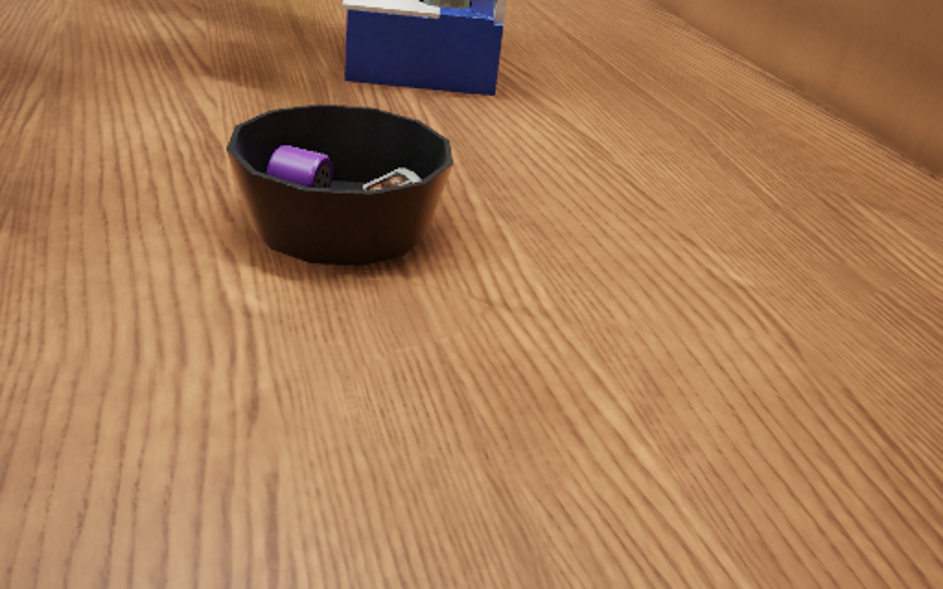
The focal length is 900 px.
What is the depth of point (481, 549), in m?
0.333
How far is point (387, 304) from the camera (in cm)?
46.7
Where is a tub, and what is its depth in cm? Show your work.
Pixel: (398, 225)
Endpoints: (235, 180), (443, 190)
Apparent span = √((443 − 235)² + (190 − 180)²) = 208 px
Actual span ≈ 11.3 cm
Distance from the camera = focal length × actual span / apparent span = 900 × 11.3 / 208 = 48.9 cm
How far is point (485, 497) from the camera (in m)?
0.356
